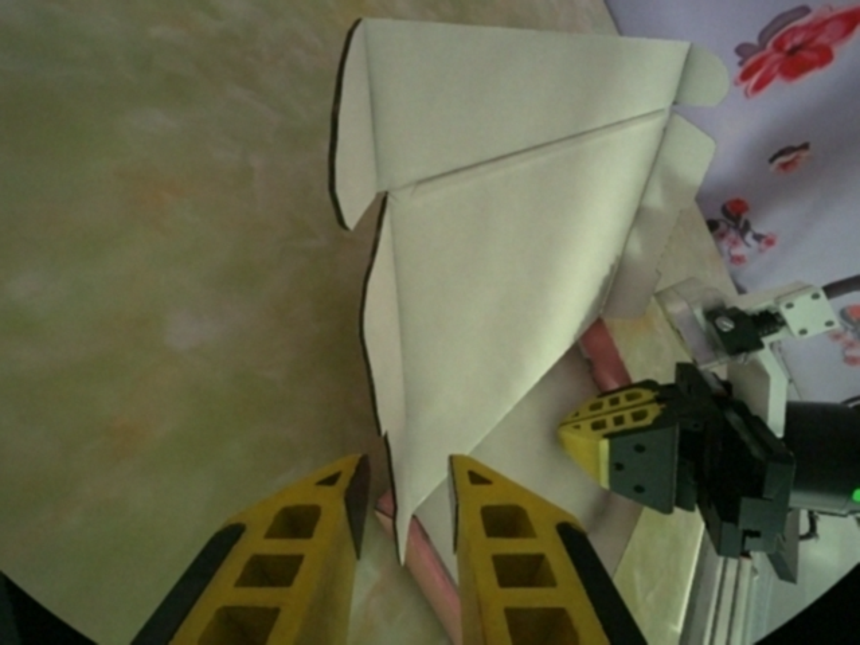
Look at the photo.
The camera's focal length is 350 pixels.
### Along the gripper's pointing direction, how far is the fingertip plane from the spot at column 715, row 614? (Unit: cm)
4.2

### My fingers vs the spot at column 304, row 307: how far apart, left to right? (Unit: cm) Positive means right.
-5.4

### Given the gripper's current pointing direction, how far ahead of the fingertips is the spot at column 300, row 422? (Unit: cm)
3.6

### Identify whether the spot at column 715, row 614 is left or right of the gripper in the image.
right

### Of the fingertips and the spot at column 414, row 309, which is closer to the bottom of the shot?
The fingertips.

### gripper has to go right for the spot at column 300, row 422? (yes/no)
No.

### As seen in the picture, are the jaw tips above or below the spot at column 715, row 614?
Above.

